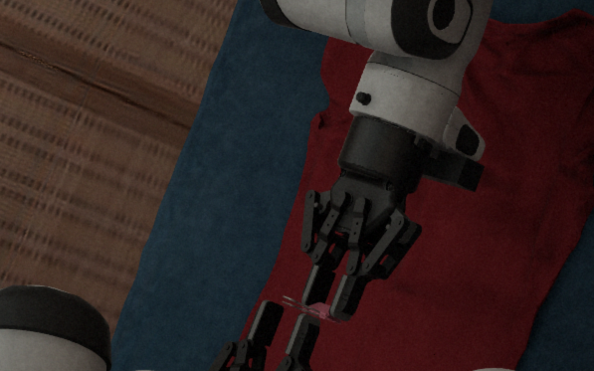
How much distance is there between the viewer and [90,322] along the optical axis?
1.588 m

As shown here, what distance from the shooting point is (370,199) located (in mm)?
2051

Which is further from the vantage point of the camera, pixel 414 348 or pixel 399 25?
pixel 414 348

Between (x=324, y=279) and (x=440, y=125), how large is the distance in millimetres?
172

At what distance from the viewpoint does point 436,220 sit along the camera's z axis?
7.375ft

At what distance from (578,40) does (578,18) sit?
0.068 ft

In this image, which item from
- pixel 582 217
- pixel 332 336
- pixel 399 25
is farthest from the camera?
pixel 332 336

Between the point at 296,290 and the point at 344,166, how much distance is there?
332mm

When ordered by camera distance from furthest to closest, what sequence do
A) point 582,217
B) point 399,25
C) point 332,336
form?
point 332,336, point 582,217, point 399,25

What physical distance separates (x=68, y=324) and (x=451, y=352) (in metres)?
0.683

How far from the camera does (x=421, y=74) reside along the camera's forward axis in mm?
2034

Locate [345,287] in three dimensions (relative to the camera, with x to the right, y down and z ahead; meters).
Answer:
(0.043, 0.089, 2.043)

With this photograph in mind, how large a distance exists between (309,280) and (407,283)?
0.640ft

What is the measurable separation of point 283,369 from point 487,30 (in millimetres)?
467

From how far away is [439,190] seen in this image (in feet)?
7.410

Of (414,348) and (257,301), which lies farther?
(257,301)

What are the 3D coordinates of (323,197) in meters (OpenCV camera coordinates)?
(0.024, 0.011, 2.104)

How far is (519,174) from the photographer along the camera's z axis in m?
2.191

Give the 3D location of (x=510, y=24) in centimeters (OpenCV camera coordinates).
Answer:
(20.6, -15.6, 225.3)

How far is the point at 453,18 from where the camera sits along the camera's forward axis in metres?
1.992

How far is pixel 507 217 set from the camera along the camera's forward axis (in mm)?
2186

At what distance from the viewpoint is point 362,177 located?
206.4 centimetres

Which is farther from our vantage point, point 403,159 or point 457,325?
point 457,325
